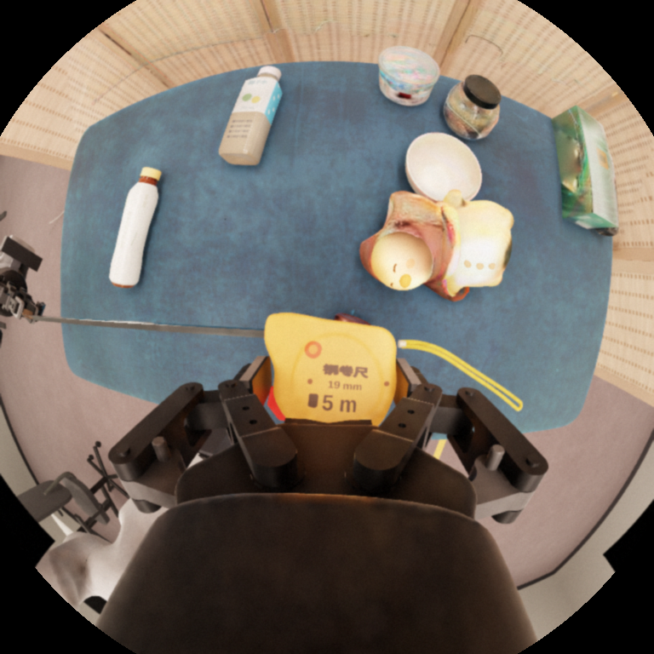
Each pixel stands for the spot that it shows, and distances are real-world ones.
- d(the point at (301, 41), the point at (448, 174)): 59.1 cm
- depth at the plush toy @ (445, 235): 27.4 cm
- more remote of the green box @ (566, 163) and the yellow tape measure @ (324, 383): the green box
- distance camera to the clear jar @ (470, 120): 27.1 cm
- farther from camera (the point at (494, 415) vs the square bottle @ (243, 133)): the square bottle @ (243, 133)
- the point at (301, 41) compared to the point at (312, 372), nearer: the point at (312, 372)
